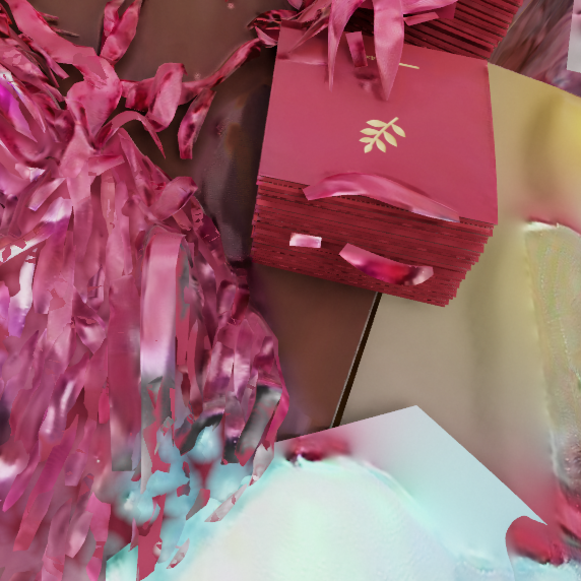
ok so the spot at (257,91) and the spot at (278,387), which one is further away from the camera in this shot
Answer:
The spot at (257,91).
Estimate depth: the spot at (512,270).
Answer:
579 mm.
From the viewpoint of this shot, is the spot at (325,46) under 1000 mm away? Reply YES or NO.
Answer:
YES.
